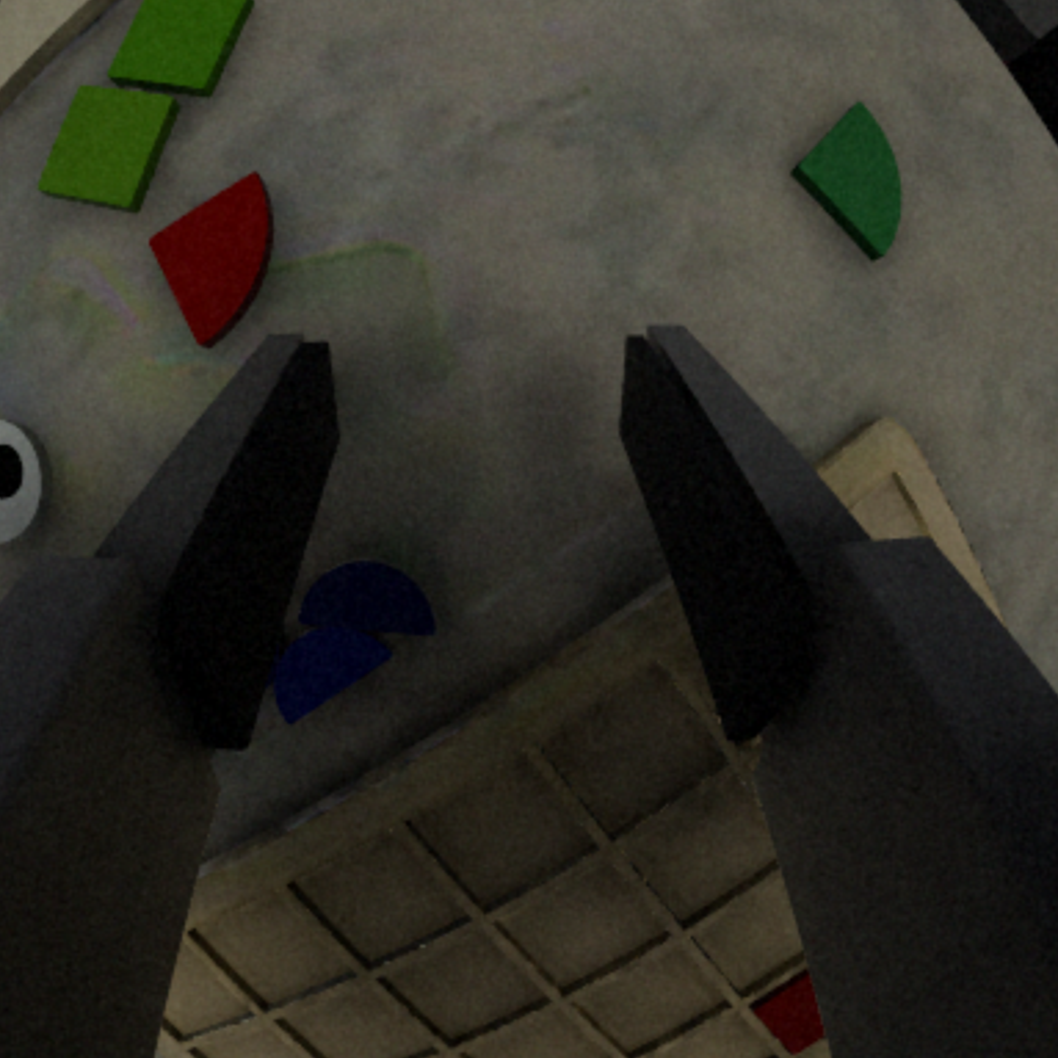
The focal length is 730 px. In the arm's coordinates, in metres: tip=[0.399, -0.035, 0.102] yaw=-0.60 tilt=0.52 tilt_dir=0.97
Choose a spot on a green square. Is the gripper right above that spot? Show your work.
Green square: at (122, 150)
Going straight down, the gripper lands at: (477, 414)
Gap right in the picture ≈ -0.069 m
Gap up in the picture ≈ 0.055 m
Picture right, in the arm's axes = (cos(yaw), sin(yaw)) = (cos(-0.60), sin(-0.60)) = (0.825, -0.565)
Picture up, in the arm's axes = (-sin(yaw), cos(yaw)) = (0.565, 0.825)
Move = gap right * picture right + gap up * picture up = -0.069 * (0.825, -0.565) + 0.055 * (0.565, 0.825) = (-0.026, 0.084) m
Target = tip + move = (0.399, -0.035) + (-0.026, 0.084) = (0.373, 0.049) m
Distance to move = sqrt((-0.026)^2 + 0.084^2) = 0.088 m
Lined up (within 0.02 m)? 0.088 >= 0.02, so no
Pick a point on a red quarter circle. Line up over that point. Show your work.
Red quarter circle: at (216, 263)
Going straight down, the gripper lands at: (477, 414)
Gap right in the picture ≈ -0.047 m
Gap up in the picture ≈ 0.030 m
Picture right, in the arm's axes = (cos(yaw), sin(yaw)) = (cos(-0.60), sin(-0.60)) = (0.825, -0.565)
Picture up, in the arm's axes = (-sin(yaw), cos(yaw)) = (0.565, 0.825)
Move = gap right * picture right + gap up * picture up = -0.047 * (0.825, -0.565) + 0.030 * (0.565, 0.825) = (-0.022, 0.051) m
Target = tip + move = (0.399, -0.035) + (-0.022, 0.051) = (0.377, 0.016) m
Distance to move = sqrt((-0.022)^2 + 0.051^2) = 0.056 m
Lined up already (within 0.02 m)? 0.056 >= 0.02, so no
